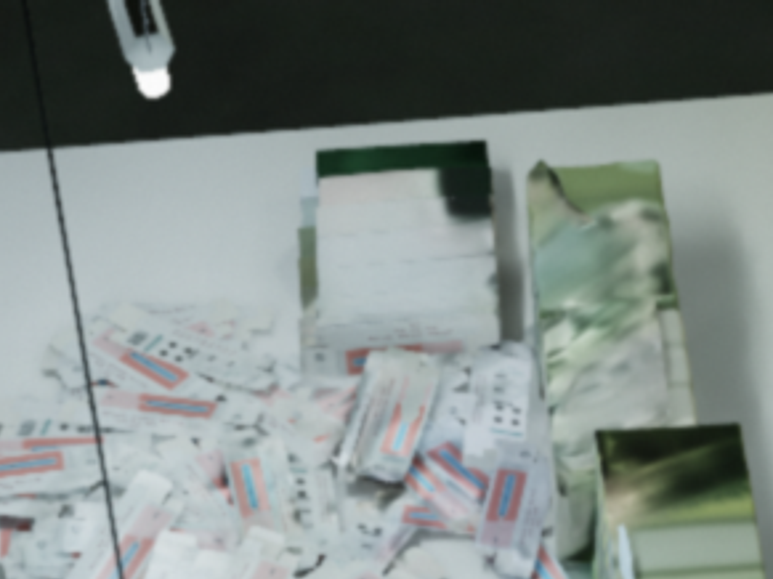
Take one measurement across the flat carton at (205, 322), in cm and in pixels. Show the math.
True size ≈ 7.4 cm
Edge pixels: (184, 329), (238, 312)
Size in pixels = √((238 - 184)² + (329 - 312)²) = 57 px
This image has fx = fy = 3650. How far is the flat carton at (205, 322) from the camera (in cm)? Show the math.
Depth = focal length × true size / size in pixels = 3650 × 7.4 / 57 = 473.9 cm
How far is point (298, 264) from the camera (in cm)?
466.9
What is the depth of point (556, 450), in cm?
420.6
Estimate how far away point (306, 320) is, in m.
4.580
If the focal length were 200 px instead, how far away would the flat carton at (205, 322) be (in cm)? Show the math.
Depth = focal length × true size / size in pixels = 200 × 7.4 / 57 = 26.0 cm
